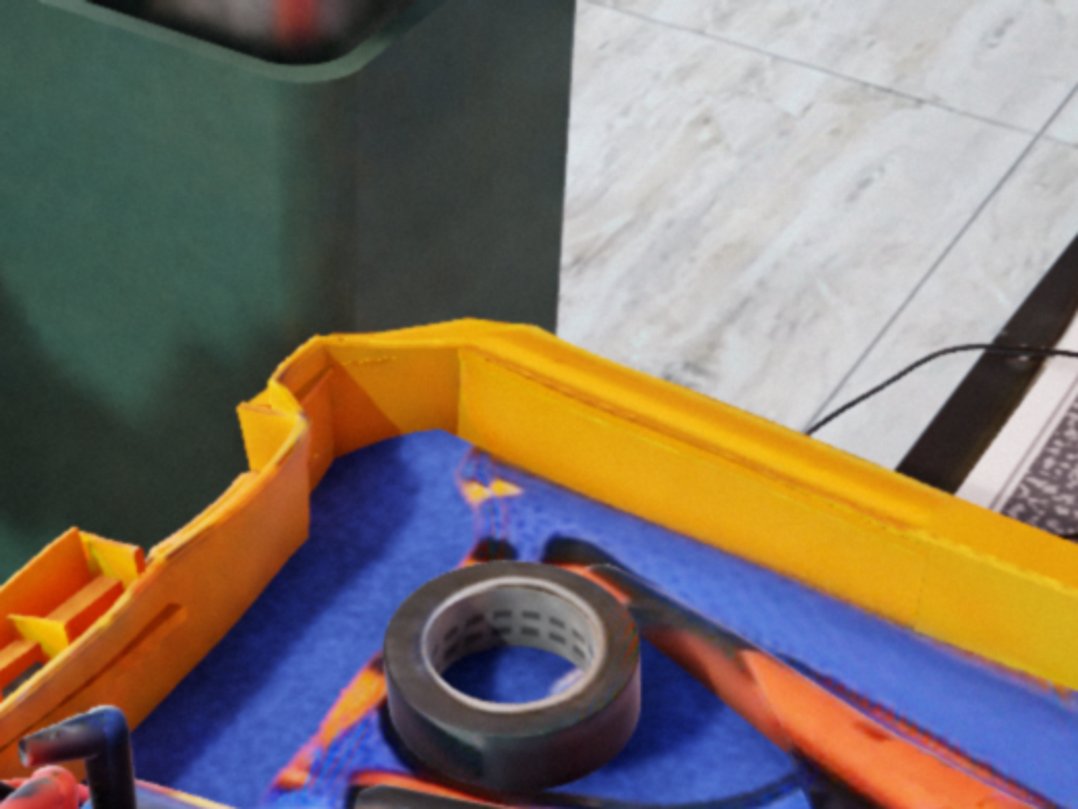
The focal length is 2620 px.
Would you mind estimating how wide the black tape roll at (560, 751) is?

5.4 cm

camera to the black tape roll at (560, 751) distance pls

54.6 cm

